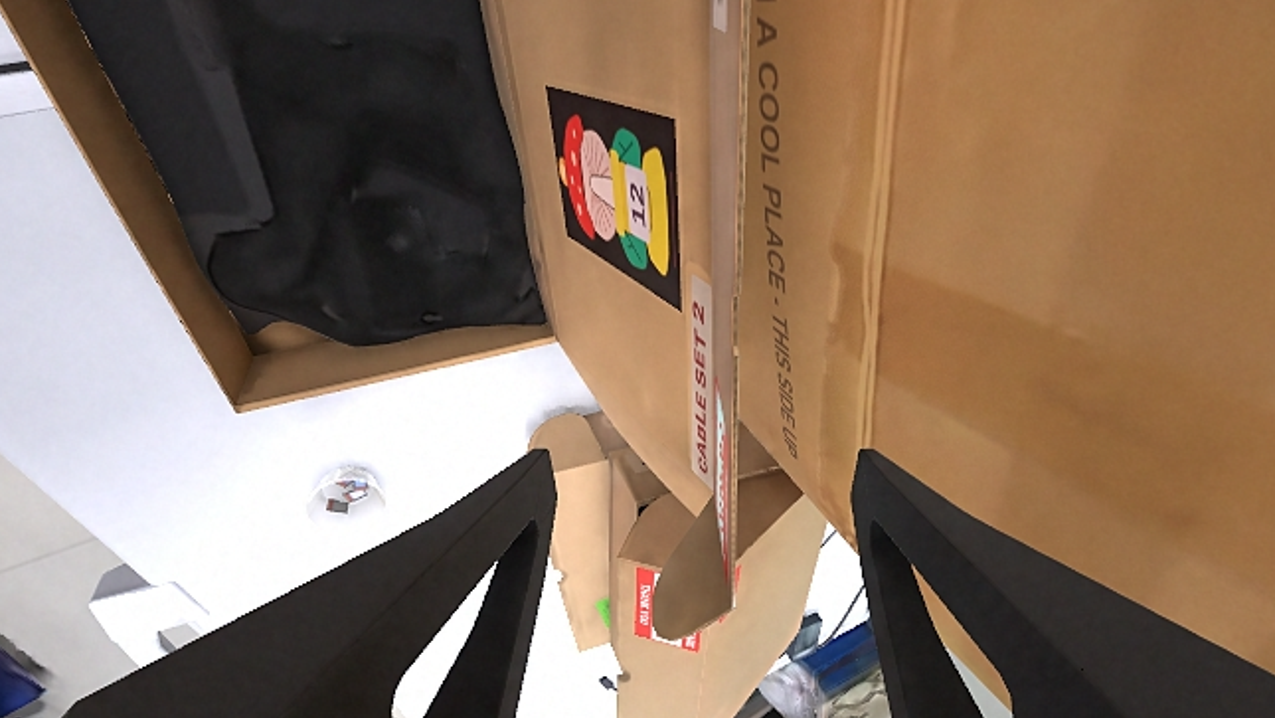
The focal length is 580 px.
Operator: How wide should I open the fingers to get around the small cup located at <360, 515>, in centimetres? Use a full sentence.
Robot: The span of the small cup located at <360, 515> from edge to edge is 6.3cm.
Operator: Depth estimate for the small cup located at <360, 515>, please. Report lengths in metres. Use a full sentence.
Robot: The distance between the lens and the small cup located at <360, 515> is 0.497m.
